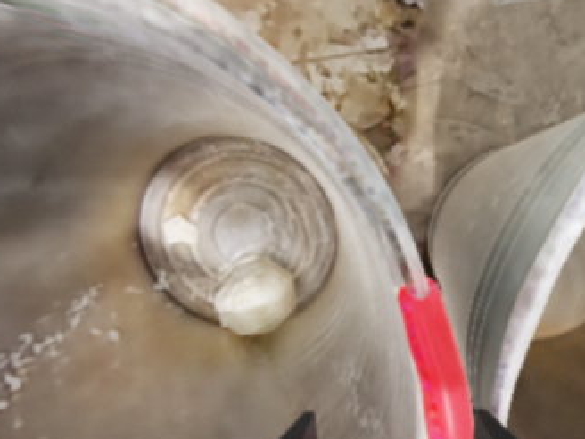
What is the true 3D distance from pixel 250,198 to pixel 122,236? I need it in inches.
5.6 inches
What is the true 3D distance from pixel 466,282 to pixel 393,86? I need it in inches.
10.3 inches
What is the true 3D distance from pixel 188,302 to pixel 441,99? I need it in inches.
15.3 inches
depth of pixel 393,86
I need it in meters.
0.394 meters
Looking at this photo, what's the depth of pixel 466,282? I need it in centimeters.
22.1 centimeters
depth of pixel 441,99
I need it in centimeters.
38.5 centimeters
